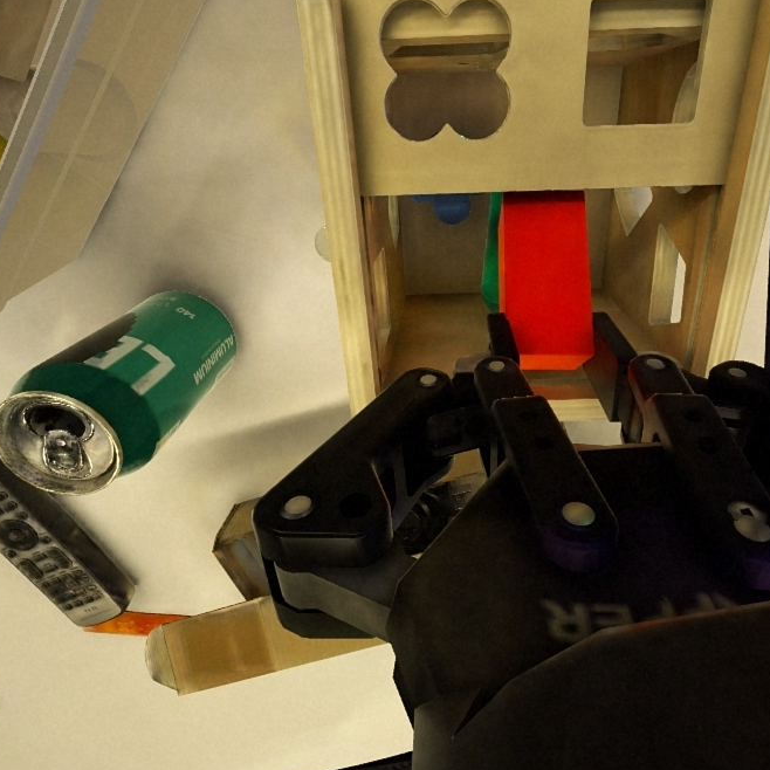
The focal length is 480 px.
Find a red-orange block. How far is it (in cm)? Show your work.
Position in the image: (558, 249)
Edge pixels: (499, 283), (589, 277)
Size in the image = sqrt((589 - 499)**2 + (283 - 277)**2) = 90 px
Physical size ~ 3.1 cm
Distance = focal length * physical size / size in the image = 480 * 3.1 / 90 = 16.5 cm
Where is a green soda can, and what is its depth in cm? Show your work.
Position in the image: (159, 373)
Edge pixels: (83, 338), (154, 456)
Size in the image = sqrt((154 - 83)**2 + (456 - 338)**2) = 138 px
Physical size ~ 6.7 cm
Distance = focal length * physical size / size in the image = 480 * 6.7 / 138 = 23.3 cm
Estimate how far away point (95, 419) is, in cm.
20.3
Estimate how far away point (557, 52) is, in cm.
14.4
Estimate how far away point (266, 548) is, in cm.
8.1
